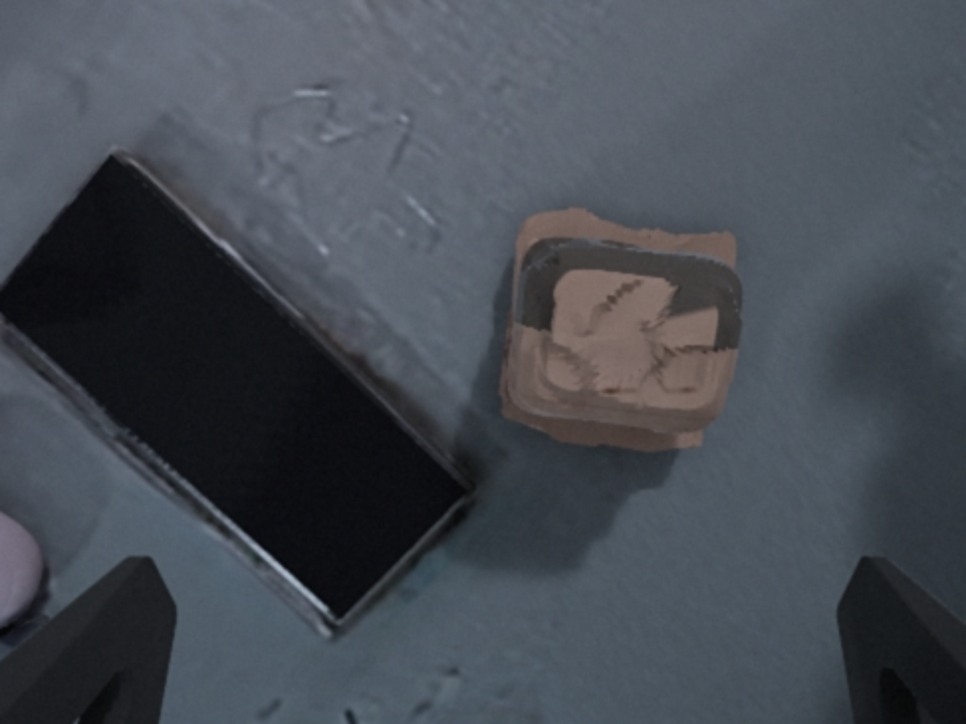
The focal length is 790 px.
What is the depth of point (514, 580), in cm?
29.4
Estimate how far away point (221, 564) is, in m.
0.30
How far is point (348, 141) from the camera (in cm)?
26.7
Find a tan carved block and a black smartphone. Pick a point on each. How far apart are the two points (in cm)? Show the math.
Tan carved block: at (578, 344), depth ~ 19.1 cm
Black smartphone: at (266, 417), depth ~ 27.5 cm
Gap in the image plane ~ 10.2 cm
Depth gap = 27.5 - 19.1 = 8.4 cm
Straight-line distance = sqrt(gap in the image plane**2 + depth gap**2) = sqrt(10.2**2 + 8.4**2) = 13.2 cm
